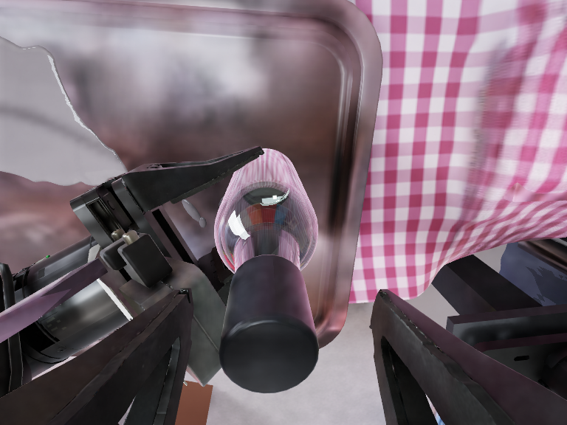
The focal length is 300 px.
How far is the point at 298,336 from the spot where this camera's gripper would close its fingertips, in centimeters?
2.6

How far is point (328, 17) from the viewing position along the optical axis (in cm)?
20.4

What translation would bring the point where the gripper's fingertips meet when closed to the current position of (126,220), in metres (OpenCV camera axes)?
(-0.098, -0.024, 0.094)

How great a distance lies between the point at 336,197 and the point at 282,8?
5.48 inches

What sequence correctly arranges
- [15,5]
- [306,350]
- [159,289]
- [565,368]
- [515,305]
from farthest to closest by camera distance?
[515,305] → [565,368] → [15,5] → [159,289] → [306,350]

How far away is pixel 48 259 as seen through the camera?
167mm

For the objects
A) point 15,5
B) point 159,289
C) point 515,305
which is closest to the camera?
point 159,289

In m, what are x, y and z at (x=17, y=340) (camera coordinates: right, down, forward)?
(-0.117, 0.056, 0.133)

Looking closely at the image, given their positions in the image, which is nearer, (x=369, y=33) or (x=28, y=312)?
(x=28, y=312)

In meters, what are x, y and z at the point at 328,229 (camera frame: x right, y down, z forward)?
(0.038, 0.015, 0.260)

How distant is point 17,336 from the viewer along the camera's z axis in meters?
0.134

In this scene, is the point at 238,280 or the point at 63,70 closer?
the point at 238,280

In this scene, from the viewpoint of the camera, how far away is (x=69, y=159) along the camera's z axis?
22.7 cm

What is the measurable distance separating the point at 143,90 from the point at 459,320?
36.0 cm

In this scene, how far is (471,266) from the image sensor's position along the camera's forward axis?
446 mm

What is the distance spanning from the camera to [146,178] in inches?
5.88

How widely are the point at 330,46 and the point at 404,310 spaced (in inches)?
7.65

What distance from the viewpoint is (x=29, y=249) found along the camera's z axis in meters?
0.250

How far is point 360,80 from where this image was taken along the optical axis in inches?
8.66

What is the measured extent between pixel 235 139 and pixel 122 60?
0.301 ft

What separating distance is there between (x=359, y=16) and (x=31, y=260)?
0.319m

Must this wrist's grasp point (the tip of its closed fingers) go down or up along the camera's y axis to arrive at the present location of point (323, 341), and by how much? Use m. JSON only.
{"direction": "down", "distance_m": 0.099}

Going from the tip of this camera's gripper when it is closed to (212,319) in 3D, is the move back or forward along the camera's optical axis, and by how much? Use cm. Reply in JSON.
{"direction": "forward", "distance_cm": 1.7}

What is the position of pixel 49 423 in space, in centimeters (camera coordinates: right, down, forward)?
(-3.2, 2.9, 4.2)

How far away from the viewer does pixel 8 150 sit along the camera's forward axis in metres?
0.222

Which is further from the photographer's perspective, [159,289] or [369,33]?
[369,33]
